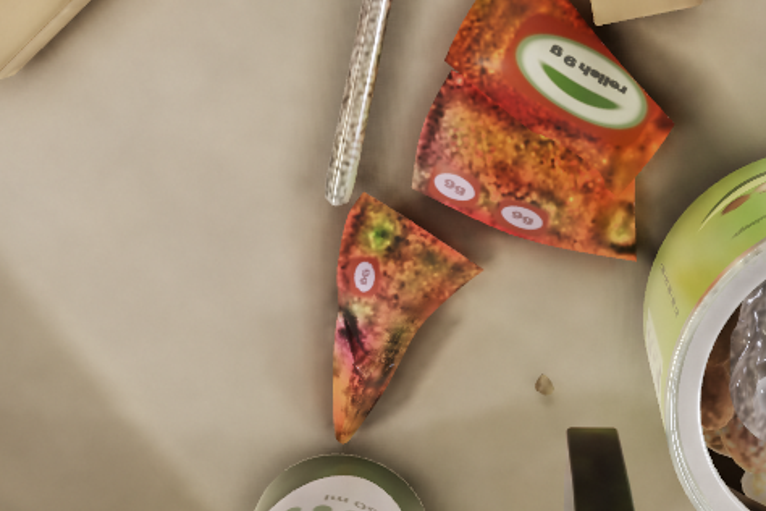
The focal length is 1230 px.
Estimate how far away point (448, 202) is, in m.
0.307
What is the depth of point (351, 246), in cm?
30.8
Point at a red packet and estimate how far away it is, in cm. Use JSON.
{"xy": [563, 194], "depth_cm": 30.4}
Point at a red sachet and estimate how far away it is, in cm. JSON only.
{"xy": [537, 23], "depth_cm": 29.1}
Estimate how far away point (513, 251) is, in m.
0.317
